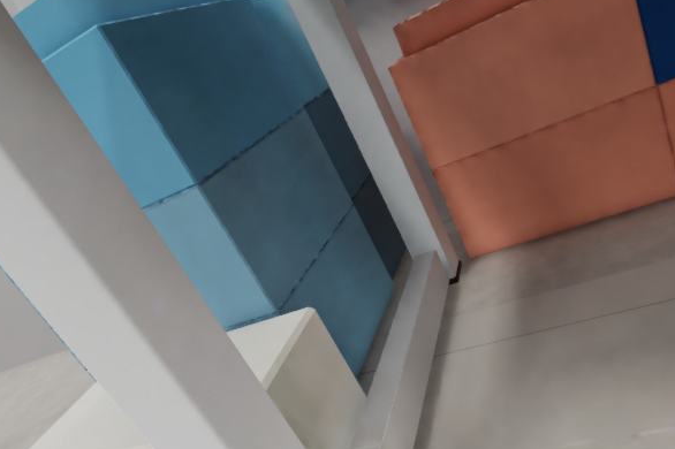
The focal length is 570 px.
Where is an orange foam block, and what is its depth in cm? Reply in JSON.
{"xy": [612, 175], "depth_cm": 75.5}
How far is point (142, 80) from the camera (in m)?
0.504
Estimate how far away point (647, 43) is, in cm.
66.7
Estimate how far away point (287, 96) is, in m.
0.743
